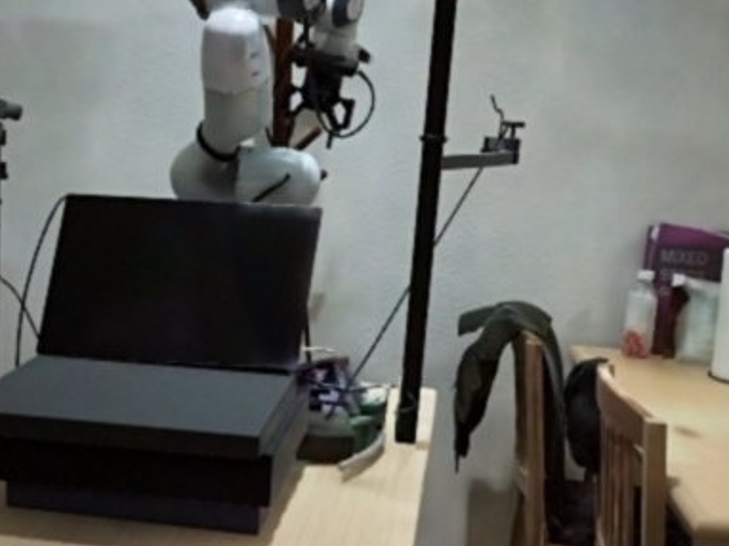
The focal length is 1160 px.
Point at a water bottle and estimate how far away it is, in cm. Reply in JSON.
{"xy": [644, 287], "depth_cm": 277.9}
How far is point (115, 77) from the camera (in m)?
2.891
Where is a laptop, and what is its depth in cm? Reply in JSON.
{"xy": [199, 365], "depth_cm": 159.0}
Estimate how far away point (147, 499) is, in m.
1.370
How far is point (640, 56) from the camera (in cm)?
277.9
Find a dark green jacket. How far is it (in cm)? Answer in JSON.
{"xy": [472, 382], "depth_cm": 258.1}
